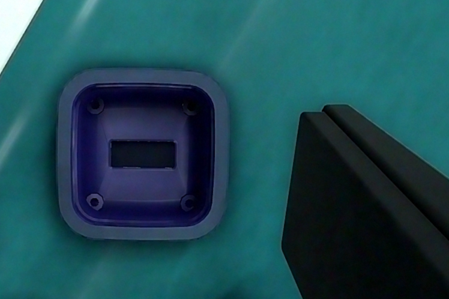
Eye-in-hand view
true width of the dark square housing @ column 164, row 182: 3 centimeters
